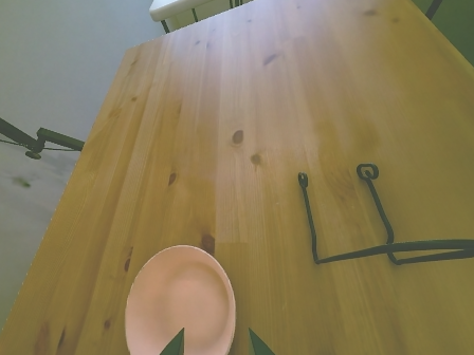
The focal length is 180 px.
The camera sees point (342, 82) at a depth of 30.7 cm.
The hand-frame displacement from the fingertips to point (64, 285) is 25.5 cm left, 6.8 cm down and 19.7 cm forward.
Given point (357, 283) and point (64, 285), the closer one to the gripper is point (357, 283).
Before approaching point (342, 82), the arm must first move 21.9 cm right and 27.9 cm up.
